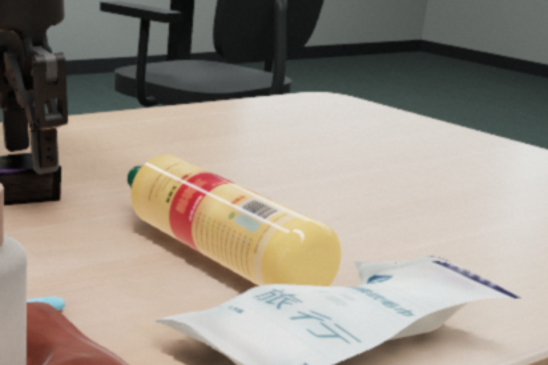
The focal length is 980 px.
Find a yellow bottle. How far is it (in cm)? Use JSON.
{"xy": [274, 257], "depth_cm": 65.9}
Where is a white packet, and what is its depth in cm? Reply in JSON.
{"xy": [268, 339], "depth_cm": 56.4}
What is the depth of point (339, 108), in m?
1.31
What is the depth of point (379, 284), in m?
0.64
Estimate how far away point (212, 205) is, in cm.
72.1
